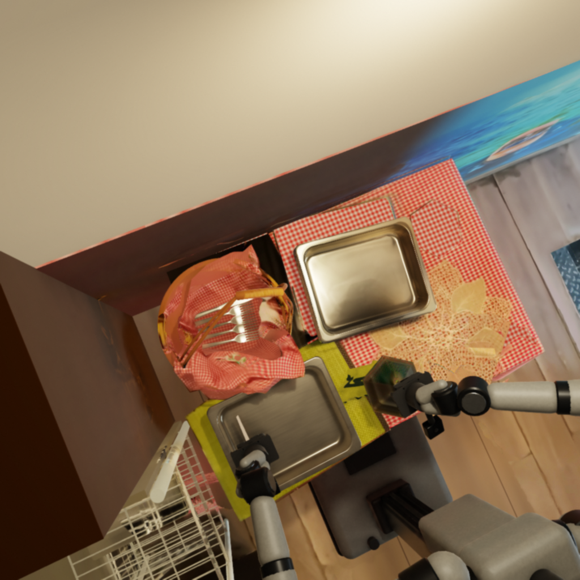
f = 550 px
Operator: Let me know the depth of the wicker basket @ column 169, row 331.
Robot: Approx. 140 centimetres
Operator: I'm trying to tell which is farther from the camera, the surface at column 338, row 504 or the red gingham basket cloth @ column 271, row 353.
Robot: The surface at column 338, row 504
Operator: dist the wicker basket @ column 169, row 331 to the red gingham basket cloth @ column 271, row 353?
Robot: Approx. 26 centimetres
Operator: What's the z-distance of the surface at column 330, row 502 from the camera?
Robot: Approx. 203 centimetres
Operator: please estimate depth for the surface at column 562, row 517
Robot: Approx. 114 centimetres
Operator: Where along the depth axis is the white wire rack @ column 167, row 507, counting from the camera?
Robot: Approx. 153 centimetres
